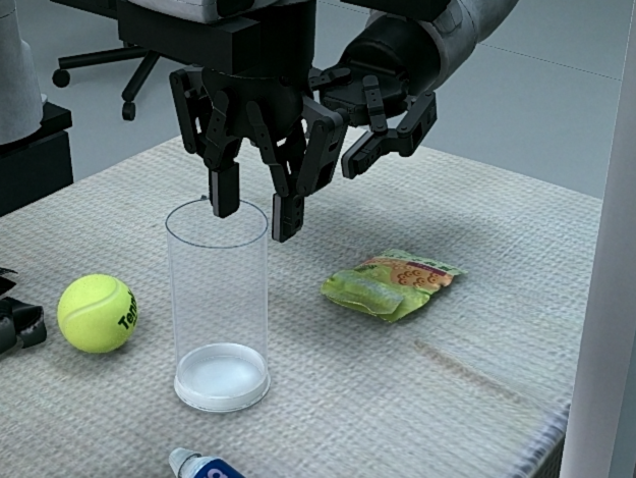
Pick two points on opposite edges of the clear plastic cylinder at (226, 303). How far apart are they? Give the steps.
Real span: about 7.1 cm
Opposite edges: (172, 304), (267, 303)
Apparent span = sqrt((267 - 172)^2 + (304 - 303)^2) = 95 px
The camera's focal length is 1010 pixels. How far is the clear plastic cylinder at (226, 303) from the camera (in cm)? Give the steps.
Depth = focal length * real span / apparent span = 1010 * 7.1 / 95 = 75.5 cm
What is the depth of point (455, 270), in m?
0.956
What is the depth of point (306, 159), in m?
0.652
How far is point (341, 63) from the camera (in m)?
0.873
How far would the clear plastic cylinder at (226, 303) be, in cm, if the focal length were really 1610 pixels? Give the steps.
Depth = focal length * real span / apparent span = 1610 * 7.1 / 95 = 120.3 cm
